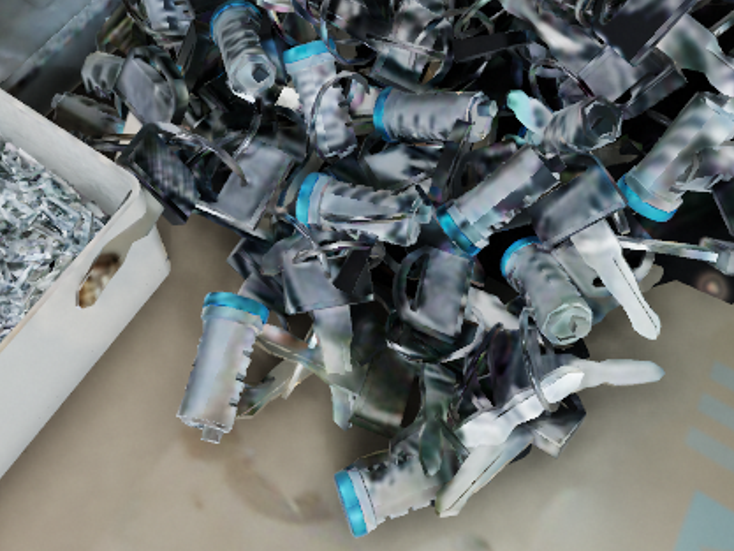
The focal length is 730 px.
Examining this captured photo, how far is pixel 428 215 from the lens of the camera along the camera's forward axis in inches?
7.05

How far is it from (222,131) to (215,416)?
0.08 metres

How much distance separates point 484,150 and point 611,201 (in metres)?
0.03

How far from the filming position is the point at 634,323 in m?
0.19

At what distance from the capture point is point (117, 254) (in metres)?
0.16

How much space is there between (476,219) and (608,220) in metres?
0.04

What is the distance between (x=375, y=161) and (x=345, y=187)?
0.72 inches

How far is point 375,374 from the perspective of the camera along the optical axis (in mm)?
188

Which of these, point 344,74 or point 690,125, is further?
point 344,74

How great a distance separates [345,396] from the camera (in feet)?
0.61

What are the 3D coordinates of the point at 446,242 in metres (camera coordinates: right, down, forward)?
(0.020, -0.009, 0.192)

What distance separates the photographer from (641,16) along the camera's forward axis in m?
0.18

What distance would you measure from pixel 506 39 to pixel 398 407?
98 mm

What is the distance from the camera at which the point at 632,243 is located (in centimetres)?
18.6

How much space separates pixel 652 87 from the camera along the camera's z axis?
0.18 m

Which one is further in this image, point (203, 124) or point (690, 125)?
point (203, 124)

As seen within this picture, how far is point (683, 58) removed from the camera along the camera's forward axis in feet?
0.58

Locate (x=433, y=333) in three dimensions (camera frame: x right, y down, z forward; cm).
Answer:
(1.6, 1.4, 18.4)

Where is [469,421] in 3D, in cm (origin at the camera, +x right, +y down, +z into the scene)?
(2.4, 3.4, 17.4)

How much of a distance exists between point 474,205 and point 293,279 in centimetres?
4.8
